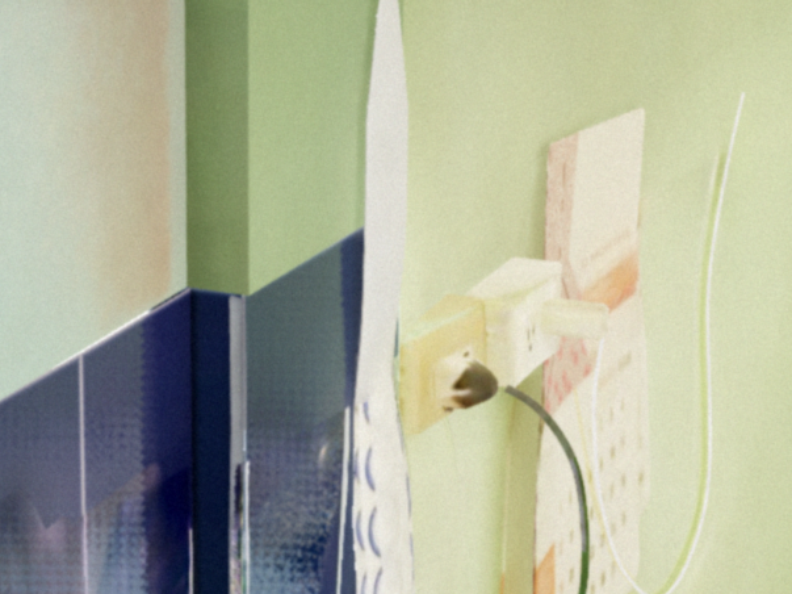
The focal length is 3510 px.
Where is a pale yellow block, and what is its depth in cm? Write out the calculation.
Position in the image: (439, 372)
Edges: (434, 306), (451, 413)
Size in pixels = √((451 − 434)² + (413 − 306)²) = 108 px
Real size ≈ 8.0 cm
Depth = focal length × real size ÷ size in pixels = 3510 × 8.0 ÷ 108 = 260.0 cm
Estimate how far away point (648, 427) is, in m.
3.15
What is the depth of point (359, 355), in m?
2.24
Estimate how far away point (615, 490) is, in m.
3.05
